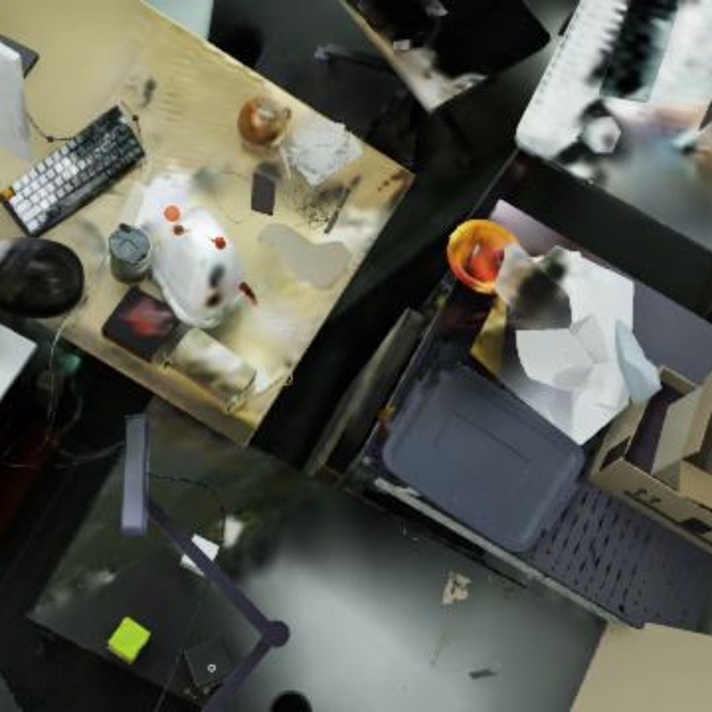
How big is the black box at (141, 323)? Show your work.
True size: about 12.2 cm
Endpoints: (123, 349), (158, 300)
Apparent size = sqrt((158 - 123)^2 + (349 - 300)^2) = 60 px
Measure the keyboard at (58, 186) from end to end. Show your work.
True size: about 32.1 cm
Endpoints: (14, 220), (132, 132)
Apparent size = sqrt((132 - 14)^2 + (220 - 132)^2) = 147 px
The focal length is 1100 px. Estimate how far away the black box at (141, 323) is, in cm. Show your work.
Distance = focal length * true size / apparent size = 1100 * 12.2 / 60 = 223.7 cm
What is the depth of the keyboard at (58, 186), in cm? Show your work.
Distance = focal length * true size / apparent size = 1100 * 32.1 / 147 = 240.2 cm
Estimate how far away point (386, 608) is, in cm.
218.2
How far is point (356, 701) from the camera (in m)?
2.109
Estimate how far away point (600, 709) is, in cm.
211.8
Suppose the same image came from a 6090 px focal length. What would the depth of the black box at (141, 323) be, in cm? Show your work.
Distance = focal length * true size / apparent size = 6090 * 12.2 / 60 = 1238.3 cm
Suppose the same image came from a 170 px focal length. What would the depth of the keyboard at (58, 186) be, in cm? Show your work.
Distance = focal length * true size / apparent size = 170 * 32.1 / 147 = 37.1 cm
